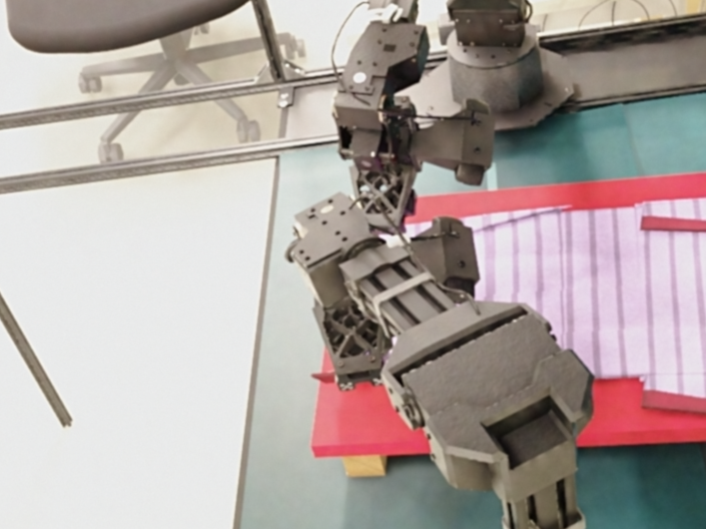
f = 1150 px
Operator: What is the depth value of the spot at 307,248? Answer in mm.
Robot: about 884 millimeters
Operator: Would the spot at 344,526 be more than 600 millimeters from the camera in this shot? (yes/no)
Robot: yes
Operator: Give the depth of the spot at 427,132 relative to the camera. Answer in mm.
Robot: about 1149 millimeters
Operator: Say the depth of the spot at 239,6. Answer in mm.
Robot: about 2632 millimeters
Operator: The spot at 503,323 further away than the spot at 303,242? (yes/no)
Robot: no
Operator: In the actual world, the spot at 303,242 is how far from the spot at 427,132? Answer in mm.
Robot: about 300 millimeters
Operator: In this picture, how far from the camera is the spot at 205,5? Answer in mm.
Robot: about 2591 millimeters
